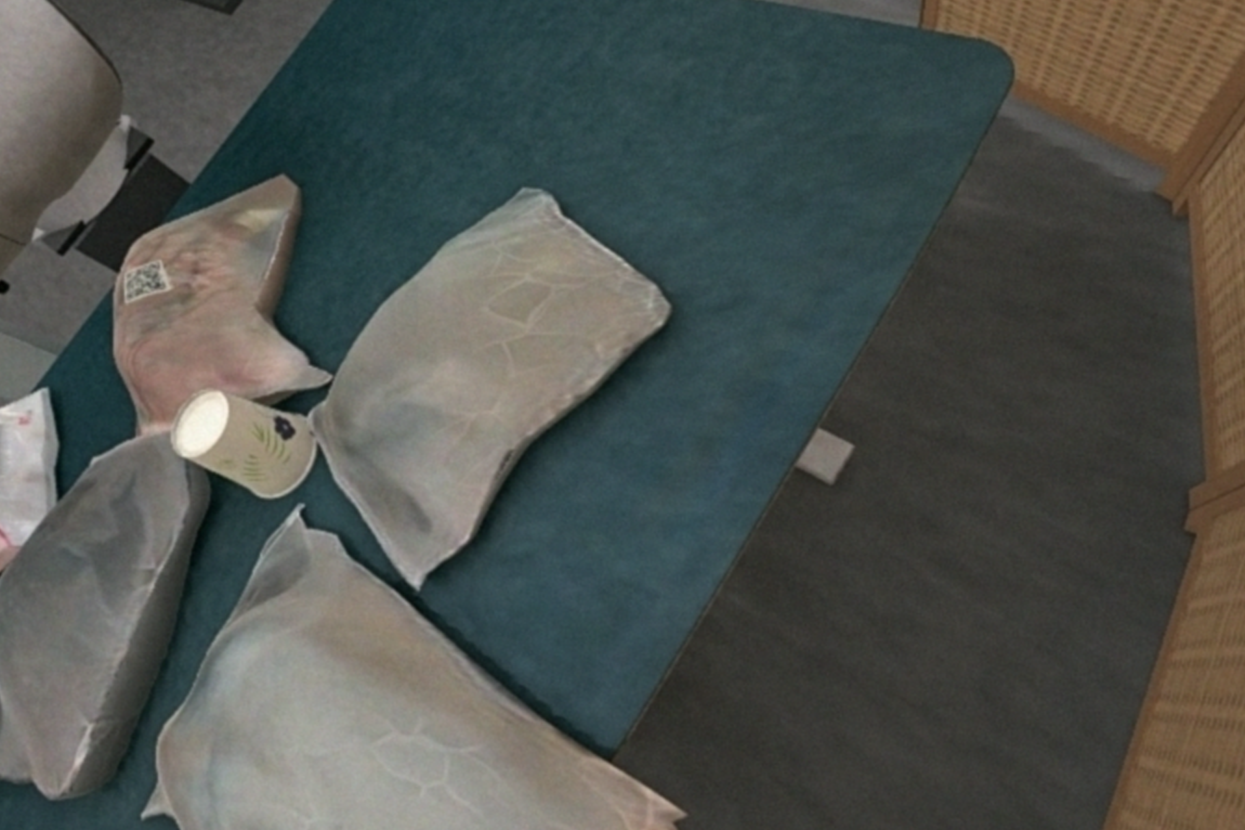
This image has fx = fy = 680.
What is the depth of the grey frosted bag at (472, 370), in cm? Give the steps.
Physical size ≈ 26.2 cm
Edges: (353, 504), (591, 238)
Size in pixels = sqrt((591 - 353)^2 + (504 - 238)^2) = 357 px
Depth = focal length * physical size / size in pixels = 680 * 26.2 / 357 = 49.9 cm
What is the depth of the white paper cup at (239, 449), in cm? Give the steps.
Physical size ≈ 5.9 cm
Edges: (226, 476), (262, 404)
Size in pixels = sqrt((262 - 226)^2 + (476 - 404)^2) = 80 px
Depth = focal length * physical size / size in pixels = 680 * 5.9 / 80 = 50.2 cm
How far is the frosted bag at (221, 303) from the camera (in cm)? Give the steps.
Physical size ≈ 15.1 cm
Edges: (113, 330), (284, 288)
Size in pixels = sqrt((284 - 113)^2 + (330 - 288)^2) = 176 px
Depth = focal length * physical size / size in pixels = 680 * 15.1 / 176 = 58.3 cm
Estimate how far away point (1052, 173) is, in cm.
114.7
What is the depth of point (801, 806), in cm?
96.3
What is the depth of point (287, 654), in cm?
43.8
